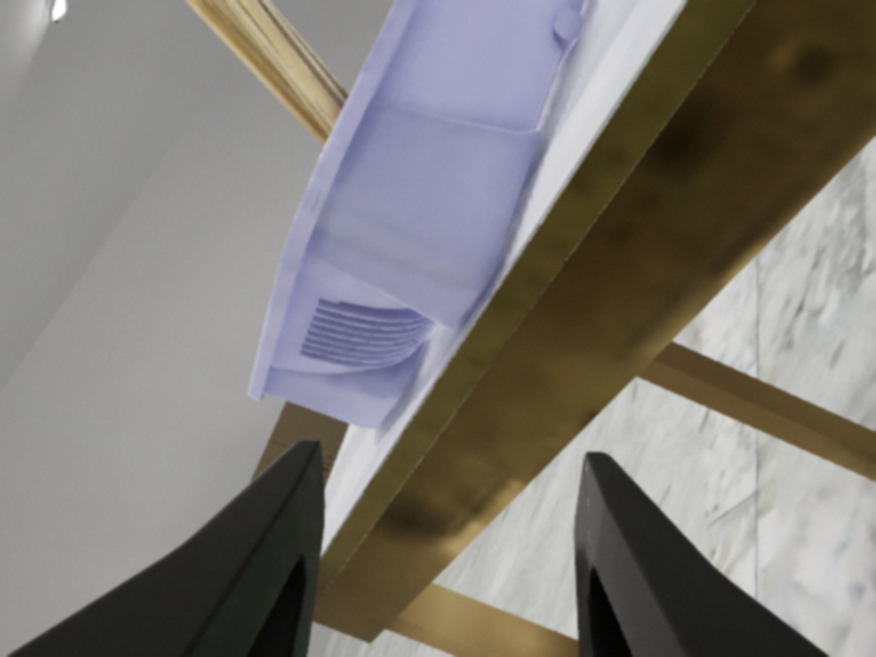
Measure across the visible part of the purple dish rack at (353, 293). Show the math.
True span ≈ 8.5 cm
Edges: (317, 162), (506, 232)
Span in the image = √((506 - 317)² + (232 - 162)²) = 202 px
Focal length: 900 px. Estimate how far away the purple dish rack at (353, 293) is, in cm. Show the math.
Distance from the camera = focal length × true span / span in the image = 900 × 8.5 / 202 = 37.9 cm
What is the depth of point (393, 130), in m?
0.386
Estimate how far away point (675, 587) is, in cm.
7.9
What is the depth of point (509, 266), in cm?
36.2
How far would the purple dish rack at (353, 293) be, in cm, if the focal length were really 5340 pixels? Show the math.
Distance from the camera = focal length × true span / span in the image = 5340 × 8.5 / 202 = 224.7 cm
